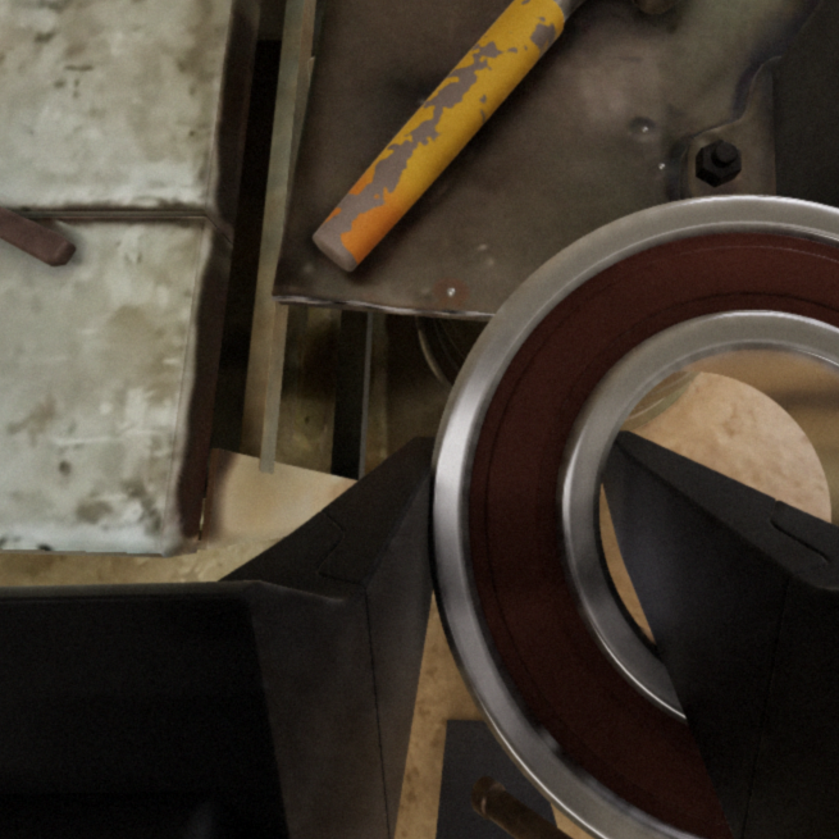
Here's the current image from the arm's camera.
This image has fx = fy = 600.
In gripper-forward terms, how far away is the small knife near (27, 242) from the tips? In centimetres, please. 23.9 cm
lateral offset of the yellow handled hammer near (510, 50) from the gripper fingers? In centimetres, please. 1.5 cm right
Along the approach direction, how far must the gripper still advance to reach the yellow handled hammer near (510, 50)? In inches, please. 7.9 in
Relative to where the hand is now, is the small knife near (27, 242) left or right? left
